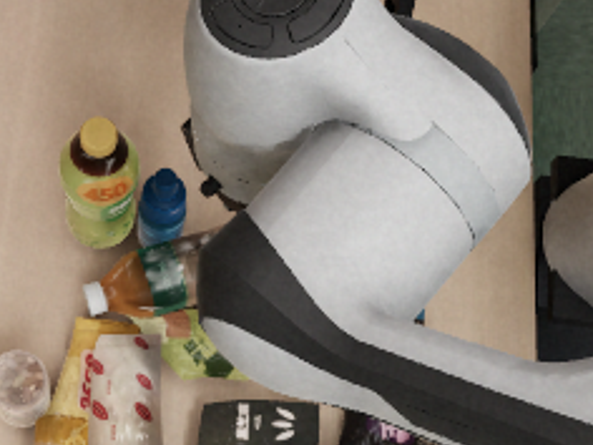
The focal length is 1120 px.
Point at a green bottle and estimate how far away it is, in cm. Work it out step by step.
Location: (99, 199)
Opposite edges: (63, 189), (135, 189)
Span in pixels = 135 − 63 = 72 px
Real span ≈ 6.2 cm
Depth = focal length × real span / span in pixels = 1120 × 6.2 / 72 = 96.4 cm
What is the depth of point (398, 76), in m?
0.496
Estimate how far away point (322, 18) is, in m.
0.482
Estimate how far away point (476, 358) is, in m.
0.440
